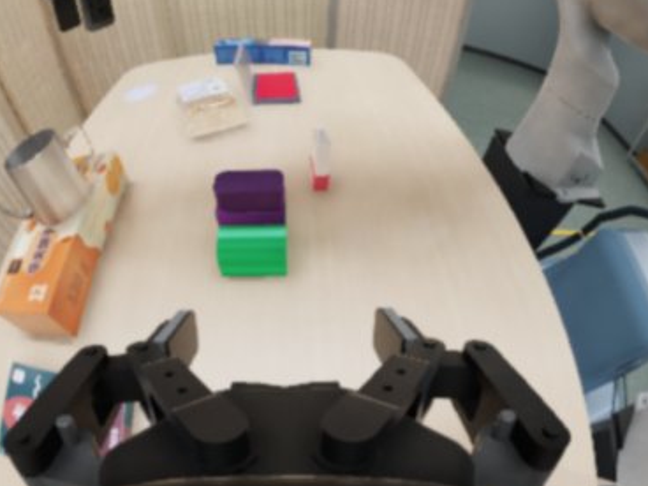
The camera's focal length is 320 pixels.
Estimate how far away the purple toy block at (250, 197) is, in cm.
27.0
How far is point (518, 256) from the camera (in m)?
0.311
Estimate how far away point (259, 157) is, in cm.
40.1
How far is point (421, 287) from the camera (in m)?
0.290
